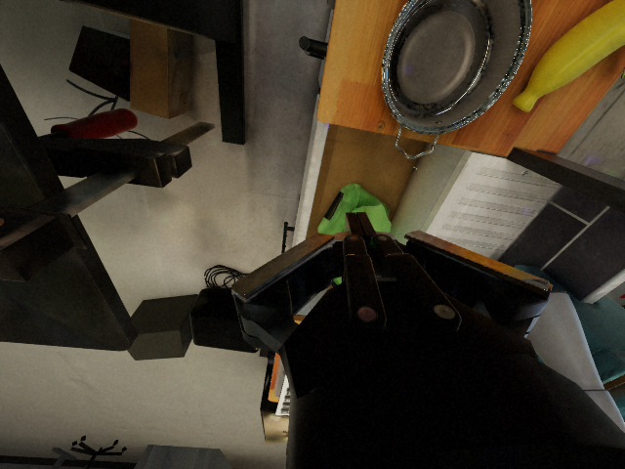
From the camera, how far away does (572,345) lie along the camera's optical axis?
14.4cm

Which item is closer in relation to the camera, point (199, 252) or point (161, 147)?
point (161, 147)

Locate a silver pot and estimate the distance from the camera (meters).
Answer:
[446,77], 0.194 meters

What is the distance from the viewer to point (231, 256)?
108.0cm

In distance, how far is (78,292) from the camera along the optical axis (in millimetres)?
162

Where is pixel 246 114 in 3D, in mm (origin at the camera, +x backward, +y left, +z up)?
(-727, 209, 380)

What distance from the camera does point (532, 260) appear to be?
27.0 centimetres

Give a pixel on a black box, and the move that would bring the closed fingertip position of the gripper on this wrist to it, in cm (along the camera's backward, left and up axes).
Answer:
(110, 58), offset (-37.8, 51.7, 41.6)

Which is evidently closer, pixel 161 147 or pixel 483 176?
pixel 161 147

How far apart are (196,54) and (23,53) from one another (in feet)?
1.59

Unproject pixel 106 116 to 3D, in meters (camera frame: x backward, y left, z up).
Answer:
(-0.213, 0.191, 0.109)

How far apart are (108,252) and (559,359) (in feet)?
4.74

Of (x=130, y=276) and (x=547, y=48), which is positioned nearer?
(x=547, y=48)

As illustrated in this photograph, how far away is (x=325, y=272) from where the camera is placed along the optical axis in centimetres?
12.6

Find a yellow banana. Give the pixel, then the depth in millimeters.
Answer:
(609,18), 155 millimeters

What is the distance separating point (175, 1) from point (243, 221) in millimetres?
702

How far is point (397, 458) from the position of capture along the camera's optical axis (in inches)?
1.38

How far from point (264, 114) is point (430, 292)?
30.79 inches

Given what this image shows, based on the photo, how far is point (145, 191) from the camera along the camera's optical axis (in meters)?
0.89

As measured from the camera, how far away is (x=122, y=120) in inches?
8.91
